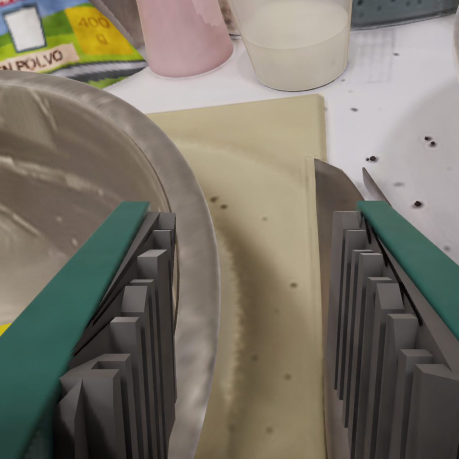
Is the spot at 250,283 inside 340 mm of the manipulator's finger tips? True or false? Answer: True.
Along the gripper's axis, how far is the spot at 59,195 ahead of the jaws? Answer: Around 207 mm.
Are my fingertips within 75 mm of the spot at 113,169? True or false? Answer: False.
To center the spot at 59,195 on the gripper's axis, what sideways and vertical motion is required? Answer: 90 mm left, 42 mm down.
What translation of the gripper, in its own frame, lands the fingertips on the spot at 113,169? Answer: 55 mm left, 21 mm down, 170 mm forward.
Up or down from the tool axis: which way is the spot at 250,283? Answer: Down.
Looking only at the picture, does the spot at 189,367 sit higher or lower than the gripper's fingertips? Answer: Lower.
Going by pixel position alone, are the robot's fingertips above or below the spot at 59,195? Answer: Below.
